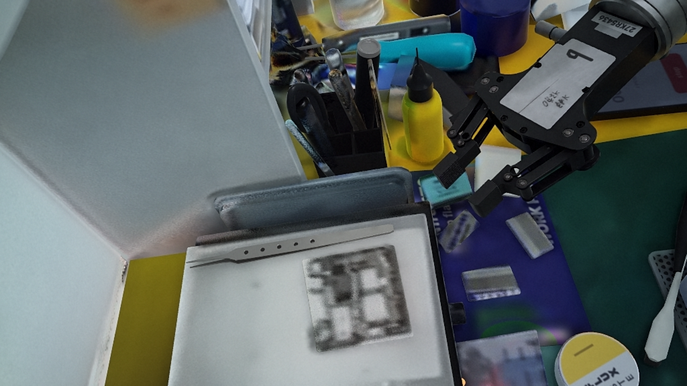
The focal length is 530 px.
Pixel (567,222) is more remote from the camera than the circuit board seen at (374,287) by 62 mm.
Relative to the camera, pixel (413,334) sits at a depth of 339 mm.
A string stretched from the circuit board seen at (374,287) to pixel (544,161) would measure 137 mm.
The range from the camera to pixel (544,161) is 318 mm.
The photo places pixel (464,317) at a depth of 372 mm.
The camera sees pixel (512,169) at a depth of 321 mm.
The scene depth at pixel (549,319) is 380 mm.
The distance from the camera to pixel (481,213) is 327 mm.
